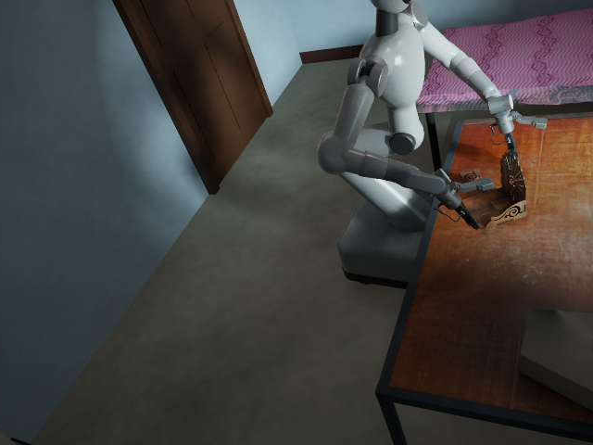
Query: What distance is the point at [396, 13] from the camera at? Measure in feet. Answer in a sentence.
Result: The point at [396, 13] sits 6.1 feet from the camera.
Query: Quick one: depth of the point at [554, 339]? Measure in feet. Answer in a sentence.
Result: The depth at the point at [554, 339] is 5.0 feet.
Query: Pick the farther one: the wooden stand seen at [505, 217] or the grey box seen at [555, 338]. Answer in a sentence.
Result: When the wooden stand seen at [505, 217] and the grey box seen at [555, 338] are compared by camera distance, the farther is the wooden stand.
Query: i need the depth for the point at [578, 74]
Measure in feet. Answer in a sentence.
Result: Relative to the camera, the point at [578, 74] sits at a depth of 8.2 feet.
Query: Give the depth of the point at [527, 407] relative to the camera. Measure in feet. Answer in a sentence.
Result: The point at [527, 407] sits 4.9 feet from the camera.
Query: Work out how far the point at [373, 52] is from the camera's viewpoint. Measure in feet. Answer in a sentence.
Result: Looking through the camera, the point at [373, 52] is about 6.0 feet away.
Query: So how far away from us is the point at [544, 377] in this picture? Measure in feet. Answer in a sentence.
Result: The estimated depth of the point at [544, 377] from the camera is 4.9 feet.
